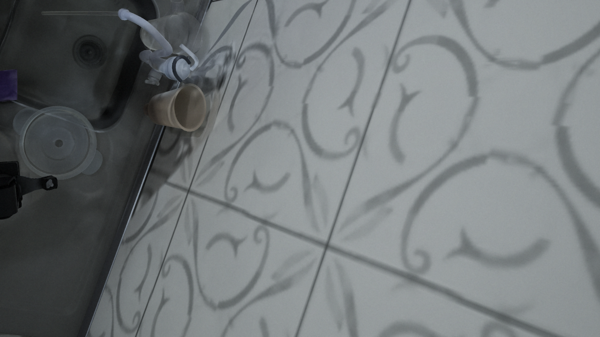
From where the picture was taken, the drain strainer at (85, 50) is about 1.63 meters away.
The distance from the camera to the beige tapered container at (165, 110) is 1.34 meters.
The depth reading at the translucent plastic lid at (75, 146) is 1.51 meters.
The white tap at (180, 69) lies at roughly 1.29 meters from the camera.
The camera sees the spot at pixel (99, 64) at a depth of 1.64 meters.
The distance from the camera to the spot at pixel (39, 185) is 1.22 meters.
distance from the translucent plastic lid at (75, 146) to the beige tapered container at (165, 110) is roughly 0.34 meters
